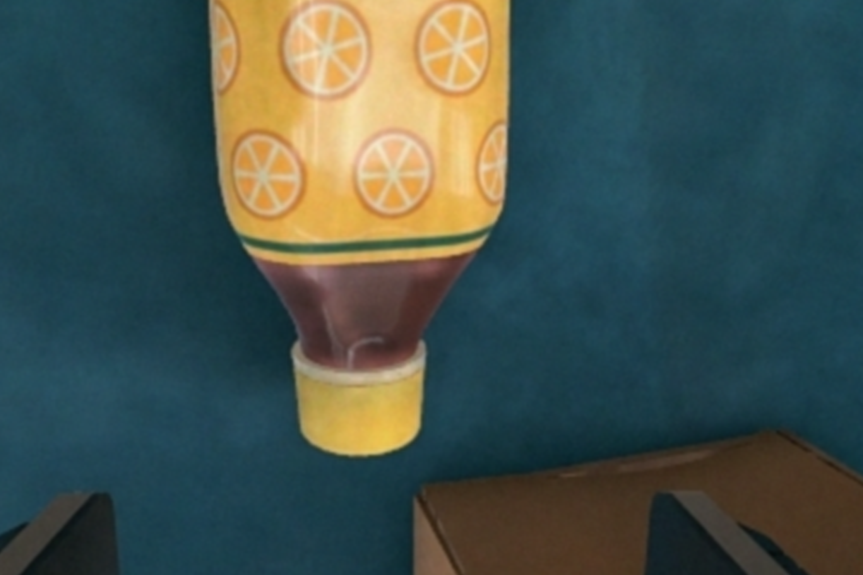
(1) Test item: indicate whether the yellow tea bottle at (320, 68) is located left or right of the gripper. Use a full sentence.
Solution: Relative to the gripper, the yellow tea bottle at (320, 68) is on the left.
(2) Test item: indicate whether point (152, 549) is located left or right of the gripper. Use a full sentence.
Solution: Relative to the gripper, point (152, 549) is on the left.
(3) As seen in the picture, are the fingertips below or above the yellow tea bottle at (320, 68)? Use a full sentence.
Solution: The fingertips appear below the yellow tea bottle at (320, 68) in the picture.
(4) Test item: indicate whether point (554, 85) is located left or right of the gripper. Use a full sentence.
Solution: Relative to the gripper, point (554, 85) is on the right.
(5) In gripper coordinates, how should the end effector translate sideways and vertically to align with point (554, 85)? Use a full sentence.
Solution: Aligning the claw with point (554, 85) in the gripper's frame takes 4.4 cm right and 8.0 cm up.
